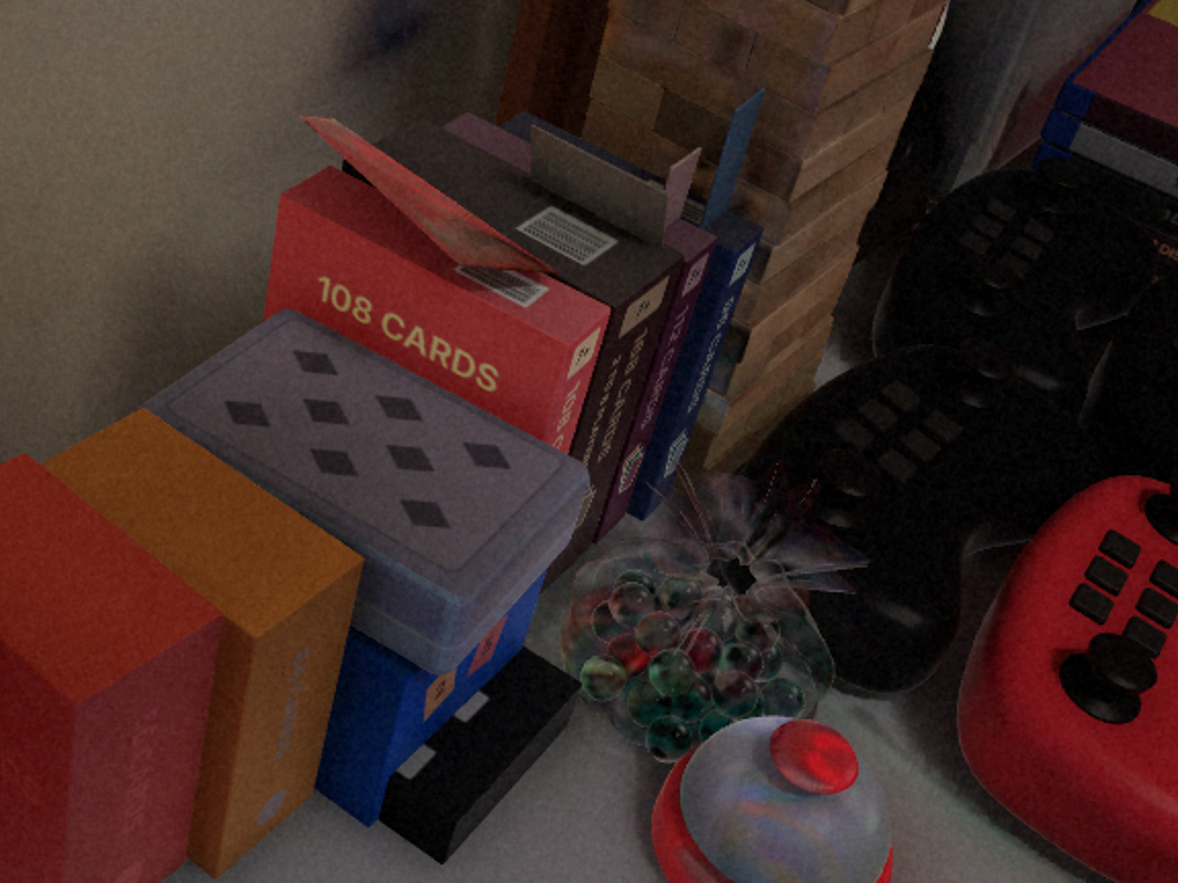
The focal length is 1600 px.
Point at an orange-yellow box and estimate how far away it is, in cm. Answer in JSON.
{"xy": [273, 605], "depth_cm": 35.5}
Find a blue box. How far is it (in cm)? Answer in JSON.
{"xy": [369, 736], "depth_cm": 40.3}
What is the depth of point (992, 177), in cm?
66.8
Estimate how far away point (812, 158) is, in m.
0.470
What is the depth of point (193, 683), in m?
0.354
